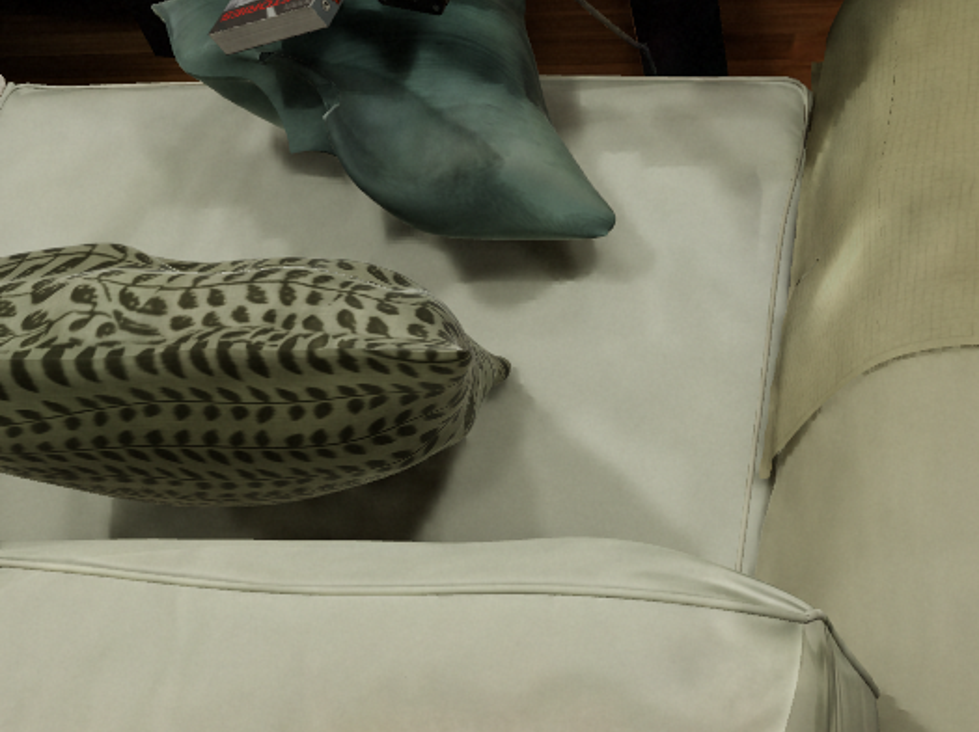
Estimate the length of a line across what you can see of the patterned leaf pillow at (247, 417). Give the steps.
True size: about 18.1 cm
Edges: (241, 506), (259, 257)
Apparent size = sqrt((259 - 241)^2 + (506 - 257)^2) = 250 px
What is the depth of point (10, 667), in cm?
76.0
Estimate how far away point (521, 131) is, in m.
1.26
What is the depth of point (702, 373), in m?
1.26
